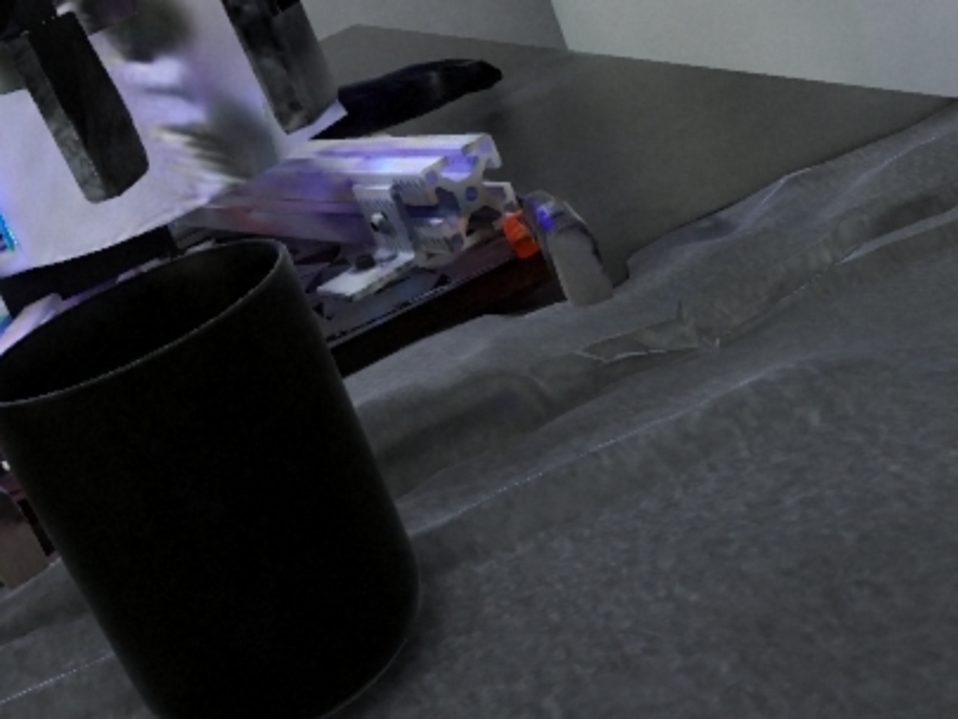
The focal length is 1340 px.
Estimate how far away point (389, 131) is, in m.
0.956
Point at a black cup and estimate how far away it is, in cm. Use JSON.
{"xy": [178, 422], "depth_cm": 29.2}
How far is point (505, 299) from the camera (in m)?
0.544
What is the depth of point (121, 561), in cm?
30.3
